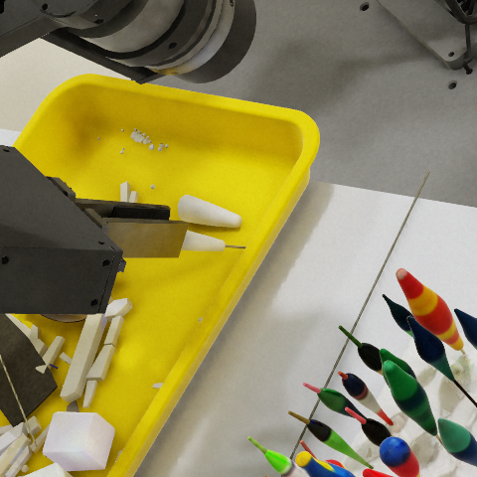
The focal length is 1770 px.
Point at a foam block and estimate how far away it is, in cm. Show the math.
Location: (66, 441)
Endpoints: (47, 432), (110, 449)
Apparent span = sqrt((110 - 47)^2 + (449 - 432)^2) = 65 px
Real span: about 4.2 cm
Distance = focal length * real span / apparent span = 1770 * 4.2 / 65 = 114.4 cm
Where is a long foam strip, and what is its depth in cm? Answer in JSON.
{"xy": [83, 360], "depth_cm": 120.6}
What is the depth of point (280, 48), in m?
2.00
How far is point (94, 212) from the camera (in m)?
1.11
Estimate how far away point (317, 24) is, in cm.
198.8
